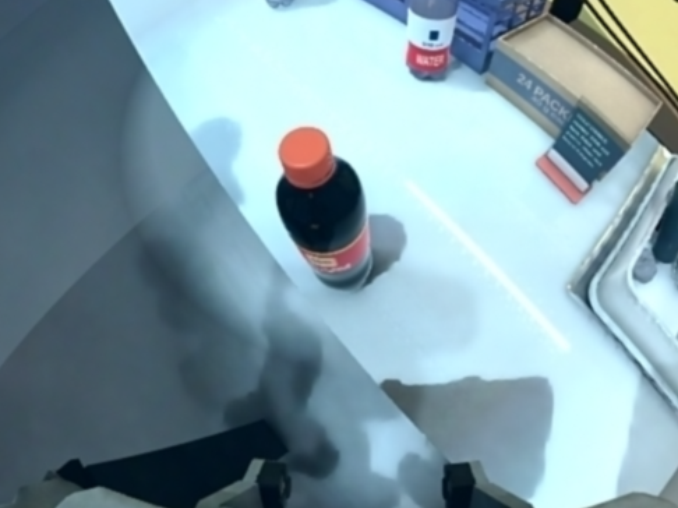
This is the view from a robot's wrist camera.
[request] Forward distance along the tool axis, fingertips to the dark drink bottle at (331, 249) (cm)?
[reply] 13.1 centimetres
[request] How far must the end effector move forward until its tips are level with point (613, 317) (cm)?
[reply] 22.2 centimetres
[request] How long is a straight line from the fingertips to point (638, 455) (cm)?
[reply] 40.6 centimetres
[request] Point (539, 489): still ahead of the fingertips after they advance 29 centimetres in the direction they face? Answer yes or no.
[reply] No
